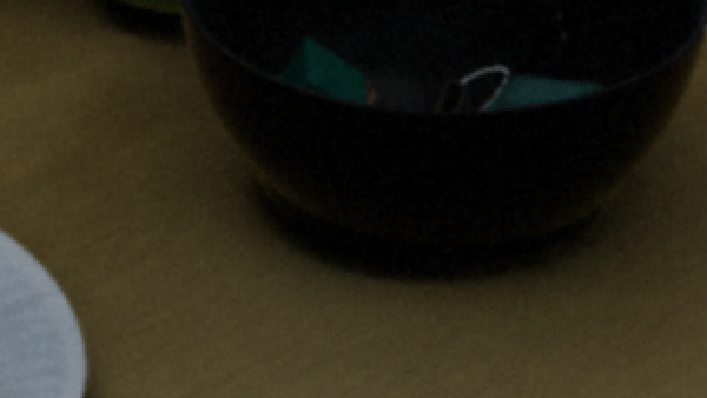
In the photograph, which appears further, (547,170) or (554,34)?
(554,34)

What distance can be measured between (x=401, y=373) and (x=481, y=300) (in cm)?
5.0

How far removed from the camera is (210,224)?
1199 mm

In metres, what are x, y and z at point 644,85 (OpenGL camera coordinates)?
(0.089, 0.035, -1.152)

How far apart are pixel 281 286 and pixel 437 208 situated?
0.06 metres

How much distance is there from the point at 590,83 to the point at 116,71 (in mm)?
171

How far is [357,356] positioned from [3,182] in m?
0.15

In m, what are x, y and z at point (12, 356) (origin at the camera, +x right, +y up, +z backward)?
(-0.101, -0.047, -1.109)

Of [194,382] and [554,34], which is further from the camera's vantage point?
[554,34]

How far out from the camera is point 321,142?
1146 mm

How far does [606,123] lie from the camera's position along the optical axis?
1.15 metres

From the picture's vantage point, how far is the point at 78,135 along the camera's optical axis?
1245 mm

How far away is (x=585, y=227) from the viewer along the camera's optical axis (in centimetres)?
120.0

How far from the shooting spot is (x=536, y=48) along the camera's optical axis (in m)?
1.25

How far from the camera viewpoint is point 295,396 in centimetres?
111.7

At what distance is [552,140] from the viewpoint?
1.14 meters

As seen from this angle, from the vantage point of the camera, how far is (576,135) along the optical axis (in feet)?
3.76

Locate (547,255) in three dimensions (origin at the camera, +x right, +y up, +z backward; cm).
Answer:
(6.2, -1.8, -119.2)

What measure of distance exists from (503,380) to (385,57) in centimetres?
18.0

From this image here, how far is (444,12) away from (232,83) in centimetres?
14.2

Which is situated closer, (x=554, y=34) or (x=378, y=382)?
(x=378, y=382)
